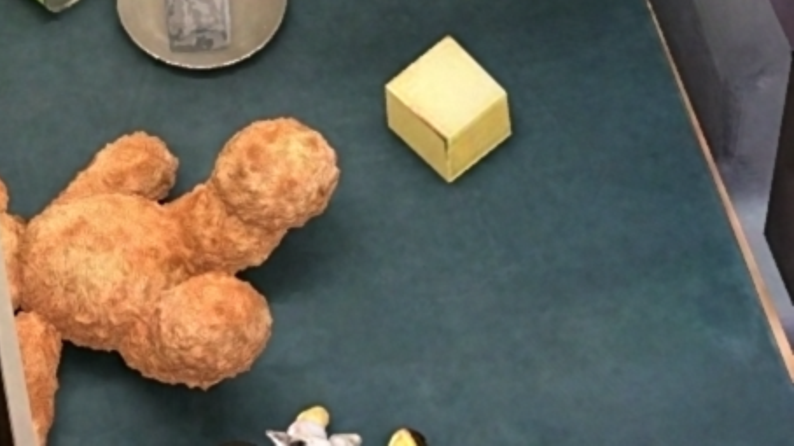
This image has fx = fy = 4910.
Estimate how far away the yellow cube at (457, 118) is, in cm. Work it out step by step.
Real size ≈ 9.3 cm
Endpoints: (406, 68), (489, 150)
Size in the image = sqrt((489 - 406)^2 + (150 - 68)^2) = 117 px
Distance from the camera = focal length * real size / size in the image = 4910 * 9.3 / 117 = 390.3 cm
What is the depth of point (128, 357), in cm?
363.1
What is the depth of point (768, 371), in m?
3.662
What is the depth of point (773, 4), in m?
4.057
